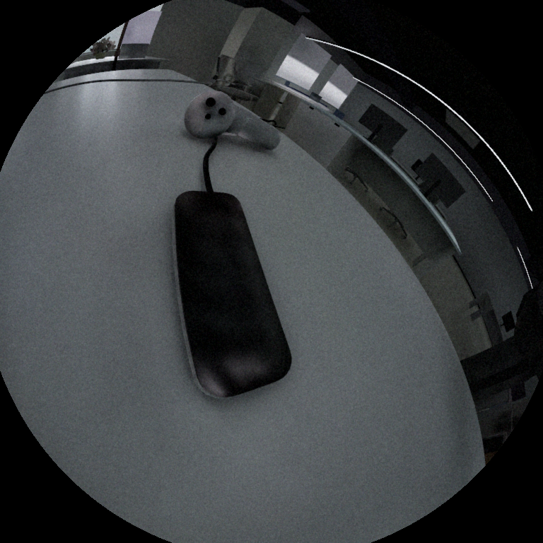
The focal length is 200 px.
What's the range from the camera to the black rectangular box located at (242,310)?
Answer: 9.3 centimeters
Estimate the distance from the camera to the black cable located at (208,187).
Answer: 13.9 centimeters
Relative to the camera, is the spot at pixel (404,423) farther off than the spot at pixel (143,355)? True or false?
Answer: true
